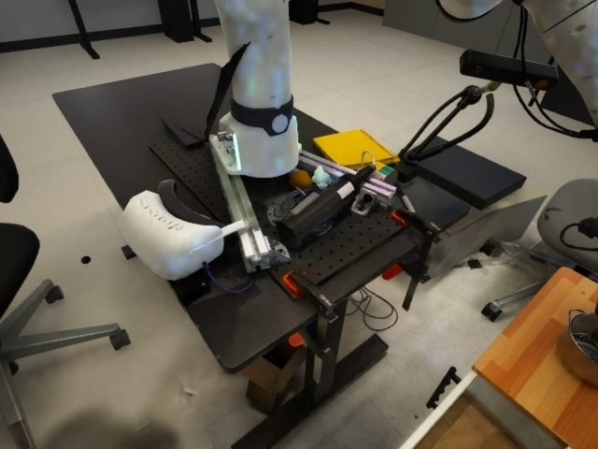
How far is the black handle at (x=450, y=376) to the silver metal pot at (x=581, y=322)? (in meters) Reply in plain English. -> Straight line: 0.28m.
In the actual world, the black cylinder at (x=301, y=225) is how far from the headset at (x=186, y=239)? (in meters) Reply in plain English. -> 0.19m or so.
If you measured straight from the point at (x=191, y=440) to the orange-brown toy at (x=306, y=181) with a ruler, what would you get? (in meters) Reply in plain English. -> Just about 0.87m.
